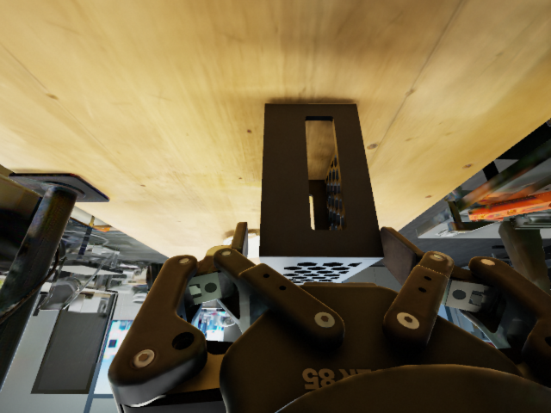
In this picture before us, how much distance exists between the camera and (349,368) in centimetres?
6.3

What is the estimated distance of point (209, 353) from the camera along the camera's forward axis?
0.073 meters

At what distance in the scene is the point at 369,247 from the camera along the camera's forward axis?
0.496ft

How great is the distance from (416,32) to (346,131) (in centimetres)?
7.3

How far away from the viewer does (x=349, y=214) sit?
0.527 feet

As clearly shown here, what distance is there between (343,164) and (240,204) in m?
0.244

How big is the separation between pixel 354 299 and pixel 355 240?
2.77 inches

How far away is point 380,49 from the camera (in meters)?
0.167

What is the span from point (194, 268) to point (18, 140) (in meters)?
0.300

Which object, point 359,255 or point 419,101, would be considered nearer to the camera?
point 359,255

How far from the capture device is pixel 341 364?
0.064 metres

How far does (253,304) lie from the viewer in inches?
3.68

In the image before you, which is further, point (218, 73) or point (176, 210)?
point (176, 210)

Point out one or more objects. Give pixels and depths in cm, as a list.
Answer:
- black basket (283,205): 16.4 cm

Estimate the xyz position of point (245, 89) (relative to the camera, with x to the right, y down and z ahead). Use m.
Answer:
(-0.024, -0.096, 0.197)

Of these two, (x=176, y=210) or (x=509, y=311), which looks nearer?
(x=509, y=311)

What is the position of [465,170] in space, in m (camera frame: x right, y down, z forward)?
(0.238, -0.045, 0.301)

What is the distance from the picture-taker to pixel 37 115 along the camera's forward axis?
0.225 m
